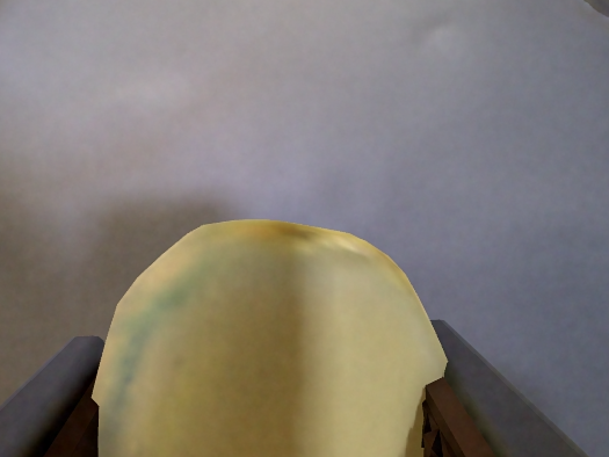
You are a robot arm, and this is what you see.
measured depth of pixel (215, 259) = 6.5cm.
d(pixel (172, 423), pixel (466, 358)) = 2.7cm.
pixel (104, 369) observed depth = 6.8cm.
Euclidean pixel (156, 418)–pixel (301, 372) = 1.2cm.
